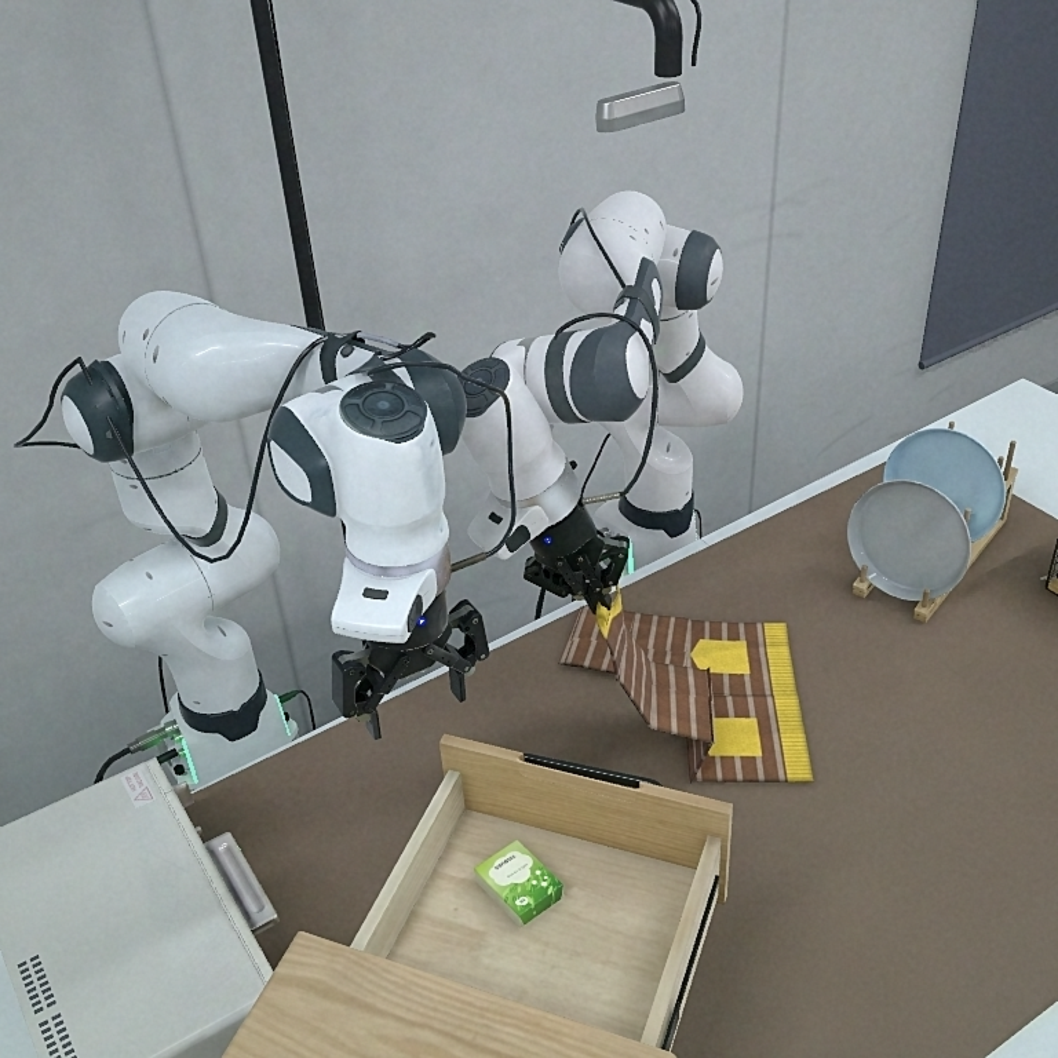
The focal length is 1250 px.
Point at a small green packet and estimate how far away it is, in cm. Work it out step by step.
Pixel: (536, 893)
Edges: (491, 856), (545, 909)
Size in pixels = √((545 - 491)² + (909 - 856)²) = 76 px
Physical size ≈ 7.6 cm
Distance from the camera = focal length × physical size / size in pixels = 1250 × 7.6 / 76 = 125.0 cm
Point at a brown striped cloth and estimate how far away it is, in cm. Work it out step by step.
Pixel: (748, 733)
Edges: (559, 662), (801, 717)
Size in pixels = √((801 - 559)² + (717 - 662)²) = 248 px
Physical size ≈ 34.5 cm
Distance from the camera = focal length × physical size / size in pixels = 1250 × 34.5 / 248 = 173.9 cm
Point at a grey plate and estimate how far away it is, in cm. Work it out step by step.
Pixel: (919, 542)
Edges: (847, 540), (971, 540)
Size in pixels = 971 - 847 = 124 px
Physical size ≈ 18.0 cm
Distance from the camera = focal length × physical size / size in pixels = 1250 × 18.0 / 124 = 181.5 cm
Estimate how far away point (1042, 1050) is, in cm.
129.7
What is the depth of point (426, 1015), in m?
1.00
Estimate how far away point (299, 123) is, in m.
1.95
